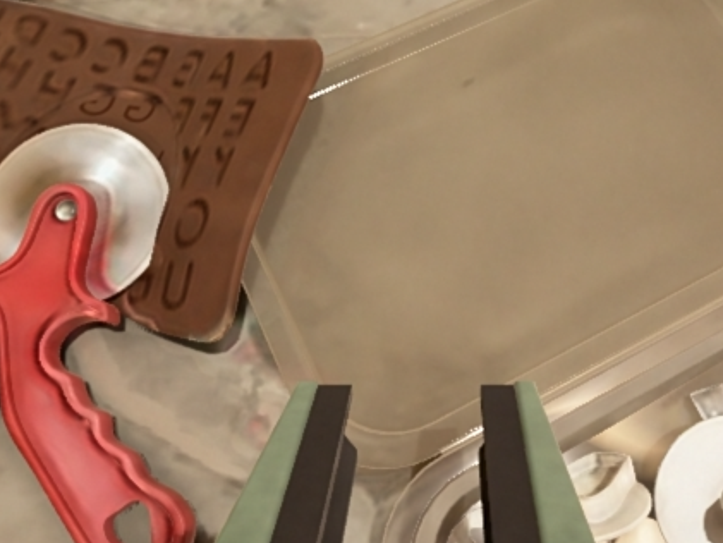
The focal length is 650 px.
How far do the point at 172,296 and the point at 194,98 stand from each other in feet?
0.26

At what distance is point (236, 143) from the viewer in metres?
0.24

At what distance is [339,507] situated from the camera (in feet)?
0.43

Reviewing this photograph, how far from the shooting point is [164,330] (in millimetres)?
234

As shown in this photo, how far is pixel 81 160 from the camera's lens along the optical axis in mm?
258

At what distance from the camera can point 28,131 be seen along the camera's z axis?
27.5cm

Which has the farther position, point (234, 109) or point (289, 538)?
point (234, 109)

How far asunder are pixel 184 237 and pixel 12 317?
0.07 metres

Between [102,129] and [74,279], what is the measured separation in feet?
0.20

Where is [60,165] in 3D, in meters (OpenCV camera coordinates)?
(-0.109, -0.038, 0.259)

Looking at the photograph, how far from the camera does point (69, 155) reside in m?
0.26

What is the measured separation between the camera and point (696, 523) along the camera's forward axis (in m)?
0.19

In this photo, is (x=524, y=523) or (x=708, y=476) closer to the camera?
(x=524, y=523)

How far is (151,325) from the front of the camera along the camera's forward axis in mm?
238

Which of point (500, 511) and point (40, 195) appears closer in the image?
point (500, 511)

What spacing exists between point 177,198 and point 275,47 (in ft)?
0.22

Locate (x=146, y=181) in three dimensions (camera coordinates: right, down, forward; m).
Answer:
(-0.077, -0.032, 0.253)
